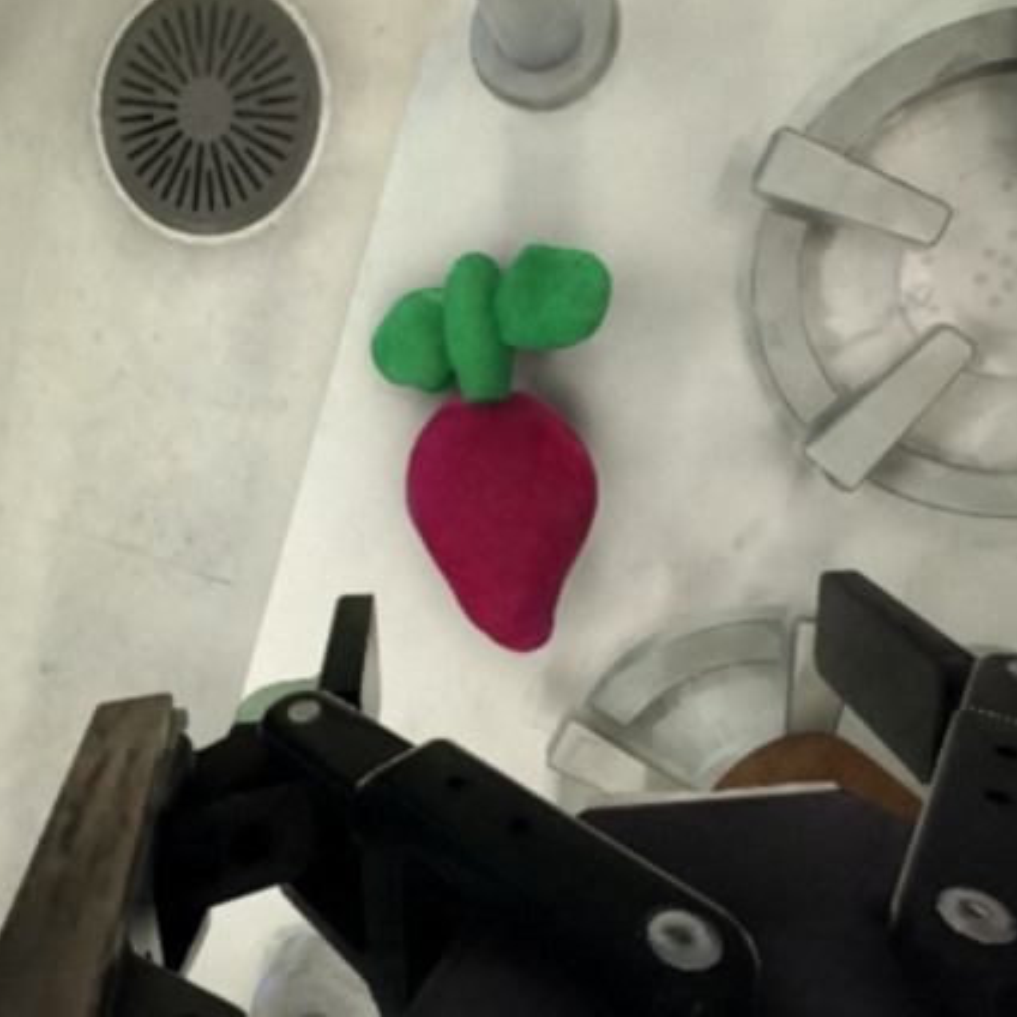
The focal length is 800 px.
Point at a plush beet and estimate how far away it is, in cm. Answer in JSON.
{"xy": [516, 519], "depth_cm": 20.8}
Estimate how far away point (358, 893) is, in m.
0.11
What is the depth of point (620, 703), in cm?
24.3
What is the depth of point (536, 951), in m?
0.07
